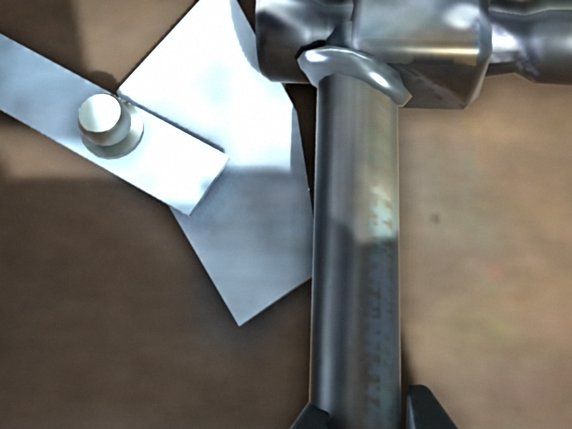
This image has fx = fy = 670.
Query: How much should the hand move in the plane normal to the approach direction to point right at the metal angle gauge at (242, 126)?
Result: left by 26 mm, then up by 36 mm
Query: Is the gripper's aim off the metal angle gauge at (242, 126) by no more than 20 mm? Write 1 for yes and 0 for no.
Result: 0
